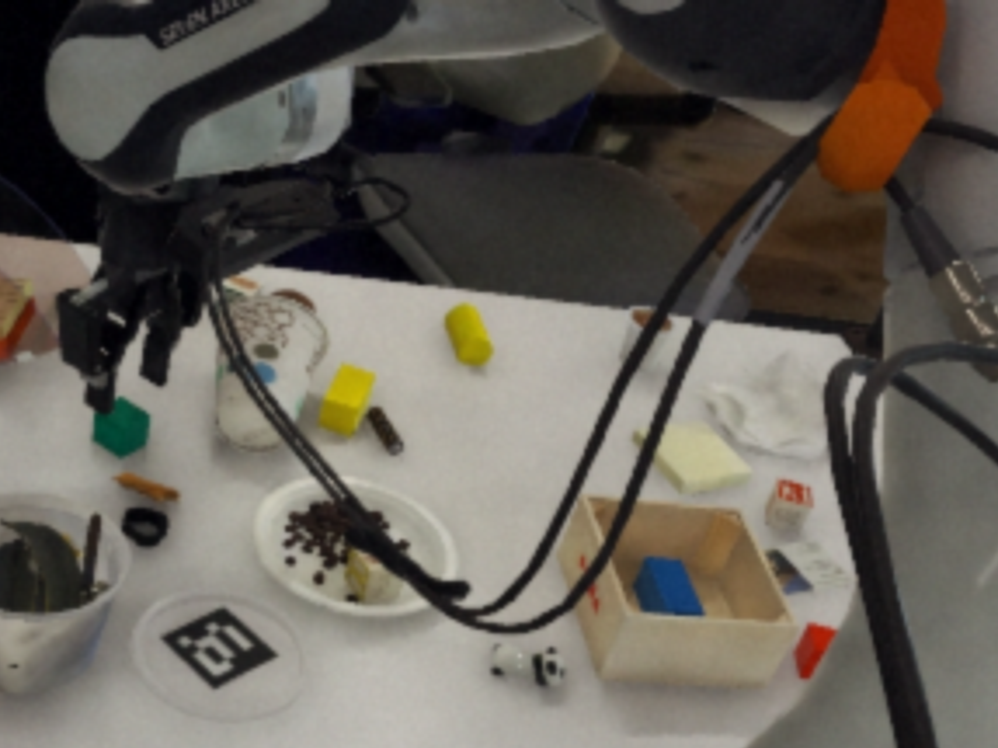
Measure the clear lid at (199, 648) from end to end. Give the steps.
Physical span ≈ 11.6 cm
Edges: (136, 627), (305, 684)
Span in pixels = √((305 − 136)² + (684 − 627)²) = 178 px
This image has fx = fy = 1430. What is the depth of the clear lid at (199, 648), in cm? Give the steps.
Distance = focal length × physical span ÷ span in pixels = 1430 × 11.6 ÷ 178 = 93.2 cm
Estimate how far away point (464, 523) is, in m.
1.103
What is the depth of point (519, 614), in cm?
103.6
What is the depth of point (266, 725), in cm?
89.6
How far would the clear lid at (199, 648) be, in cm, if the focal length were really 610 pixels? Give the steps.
Distance = focal length × physical span ÷ span in pixels = 610 × 11.6 ÷ 178 = 39.8 cm
